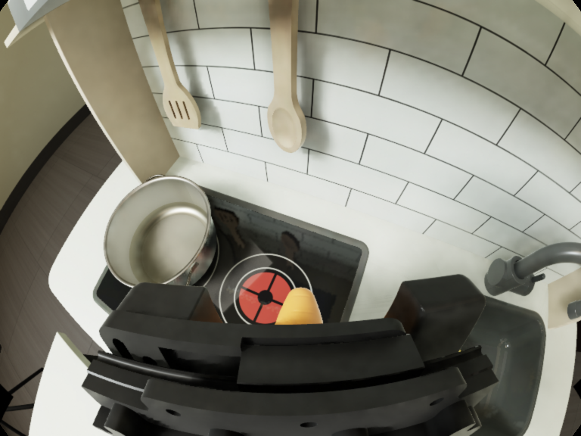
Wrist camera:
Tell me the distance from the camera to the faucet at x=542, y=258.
about 14.4 centimeters
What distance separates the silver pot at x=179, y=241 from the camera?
about 25.4 centimeters
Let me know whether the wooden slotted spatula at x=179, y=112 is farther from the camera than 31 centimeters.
no
